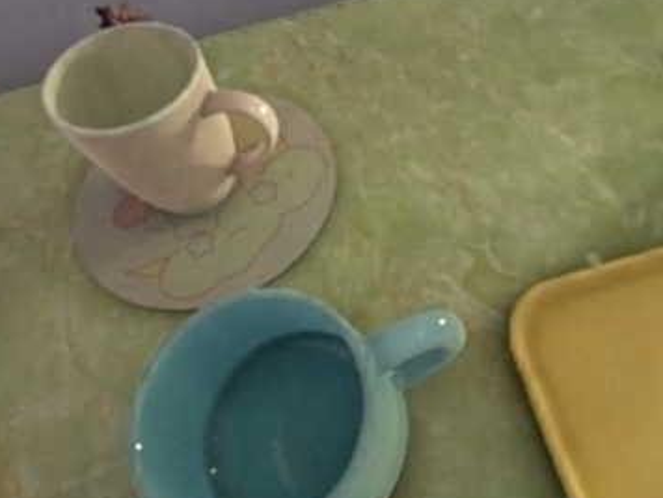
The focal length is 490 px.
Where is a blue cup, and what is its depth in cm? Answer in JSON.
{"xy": [248, 396], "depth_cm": 25.2}
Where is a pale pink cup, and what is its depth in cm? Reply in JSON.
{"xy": [127, 88], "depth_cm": 29.8}
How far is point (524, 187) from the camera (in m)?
0.334
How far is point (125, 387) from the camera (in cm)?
27.3
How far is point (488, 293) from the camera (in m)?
0.296
